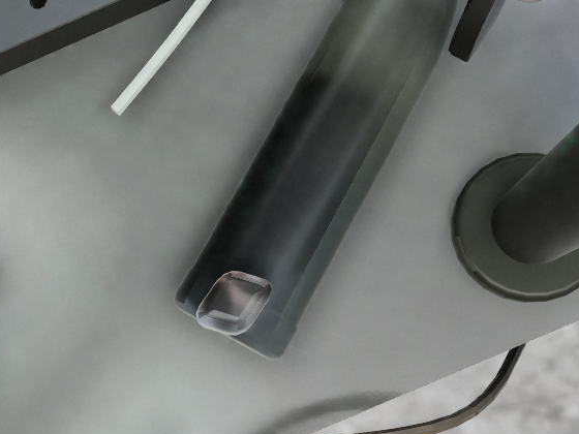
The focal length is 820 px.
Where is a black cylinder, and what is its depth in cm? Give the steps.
Pixel: (375, 72)
Edges: (269, 131), (372, 185)
Apparent span = √((372 − 269)² + (185 − 131)²) = 116 px
True span ≈ 3.8 cm
Distance from the camera = focal length × true span ÷ apparent span = 820 × 3.8 ÷ 116 = 26.9 cm
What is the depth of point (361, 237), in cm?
29.0
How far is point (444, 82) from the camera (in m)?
0.296
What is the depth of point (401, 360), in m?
0.282
